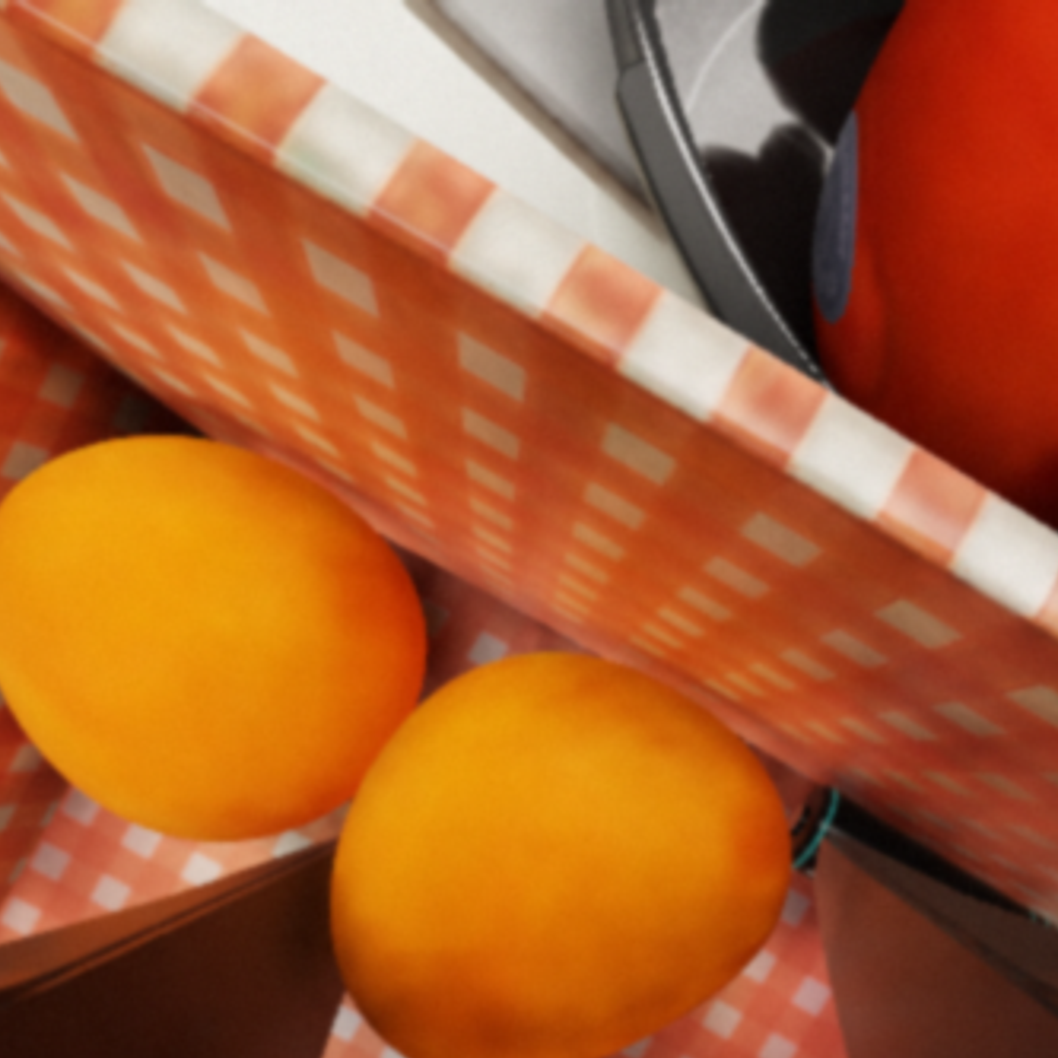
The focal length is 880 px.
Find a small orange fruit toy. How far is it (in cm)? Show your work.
Position in the image: (589, 795)
Edges: (381, 1038), (708, 712)
Size in pixels = sqrt((708 - 381)**2 + (1038 - 712)**2) = 462 px
True size ~ 5.4 cm
Distance = focal length * true size / size in pixels = 880 * 5.4 / 462 = 10.3 cm
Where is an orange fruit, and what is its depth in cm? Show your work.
Position in the image: (185, 570)
Edges: (79, 787), (301, 474)
Size in pixels = sqrt((301 - 79)**2 + (787 - 474)**2) = 384 px
True size ~ 4.4 cm
Distance = focal length * true size / size in pixels = 880 * 4.4 / 384 = 10.1 cm
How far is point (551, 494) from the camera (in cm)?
7.1
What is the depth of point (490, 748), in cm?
10.2
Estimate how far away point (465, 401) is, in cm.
6.2
